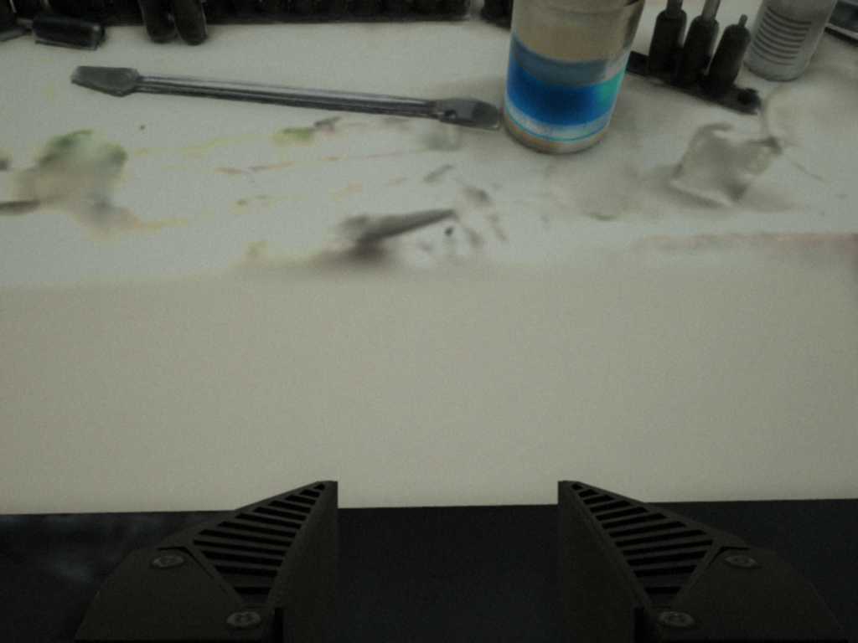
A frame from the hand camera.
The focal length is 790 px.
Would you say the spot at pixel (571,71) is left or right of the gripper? right
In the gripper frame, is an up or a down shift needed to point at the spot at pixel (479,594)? down
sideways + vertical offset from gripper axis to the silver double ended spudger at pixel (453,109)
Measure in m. 0.006 right / 0.127 up
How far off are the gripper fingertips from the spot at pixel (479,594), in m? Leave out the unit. 0.042
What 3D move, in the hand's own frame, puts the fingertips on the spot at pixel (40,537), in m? 0.112 left / 0.013 down / 0.040 forward
